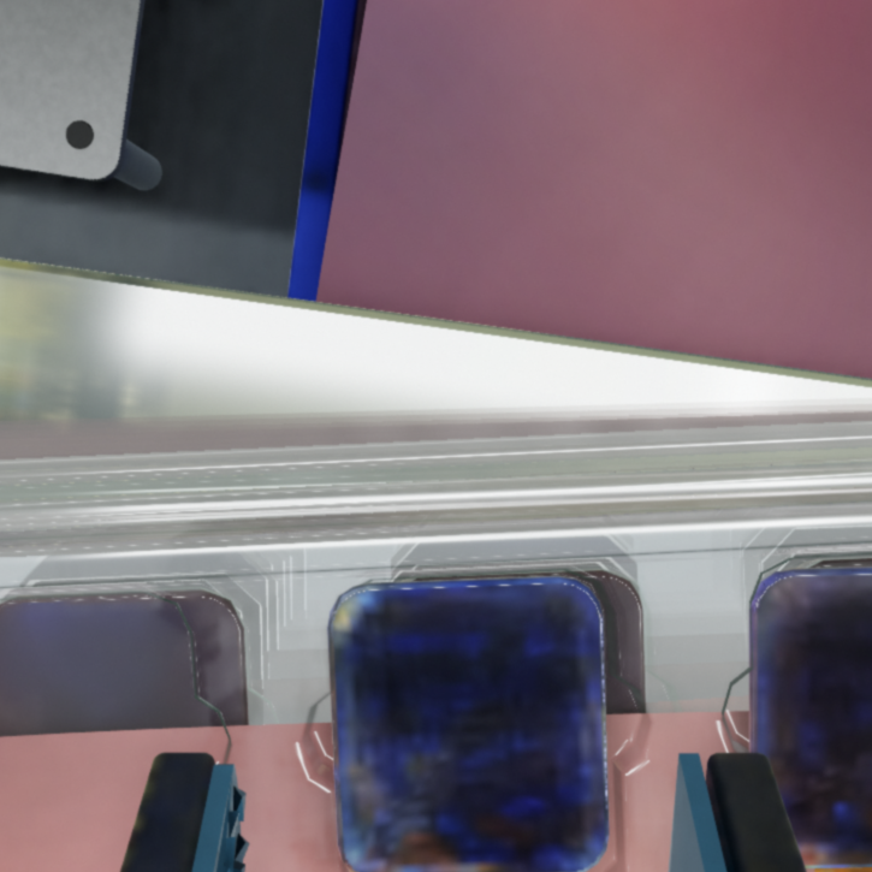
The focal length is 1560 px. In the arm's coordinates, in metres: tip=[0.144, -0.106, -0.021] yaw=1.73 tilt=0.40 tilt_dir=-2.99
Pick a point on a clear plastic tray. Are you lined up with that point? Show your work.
Clear plastic tray: pixel (36, 485)
Going straight down, the gripper lands at: (456, 742)
Error right in the picture ≈ -0.055 m
Error up in the picture ≈ 0.031 m
Picture right, in the arm's axes = (cos(yaw), sin(yaw)) = (cos(1.73), sin(1.73)) = (-0.159, 0.987)
Picture up, in the arm's axes = (-sin(yaw), cos(yaw)) = (-0.987, -0.159)
Move = error right × picture right + error up × picture up = -0.055 × (-0.159, 0.987) + 0.031 × (-0.987, -0.159) = (-0.022, -0.059) m
New position = tip + move = (0.144, -0.106) + (-0.022, -0.059) = (0.122, -0.165) m
Distance to move = √((-0.022)² + (-0.059)²) = 0.063 m
Lined up (within 0.02 m)? 0.063 ≥ 0.02, so no
